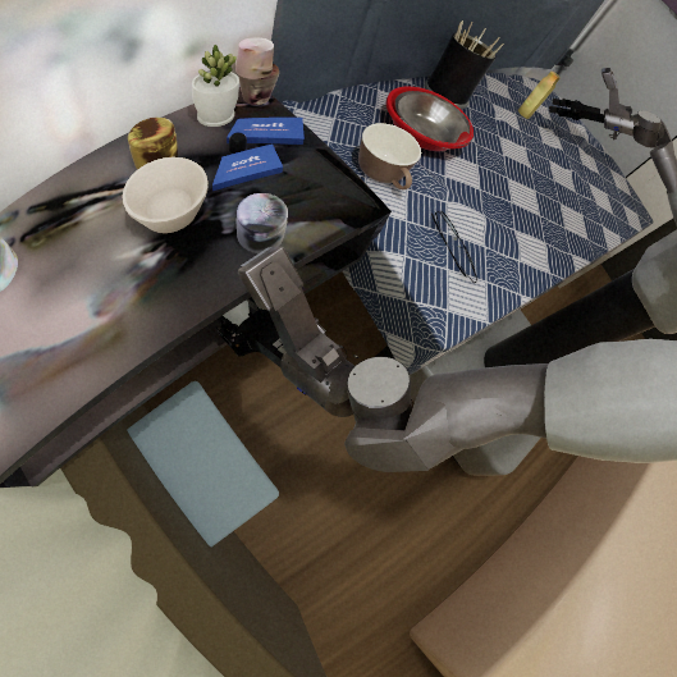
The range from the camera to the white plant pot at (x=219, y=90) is 18.6 inches.
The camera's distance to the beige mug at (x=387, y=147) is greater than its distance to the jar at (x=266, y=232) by 9.1 inches.
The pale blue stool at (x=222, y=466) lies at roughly 28.1 inches from the camera.
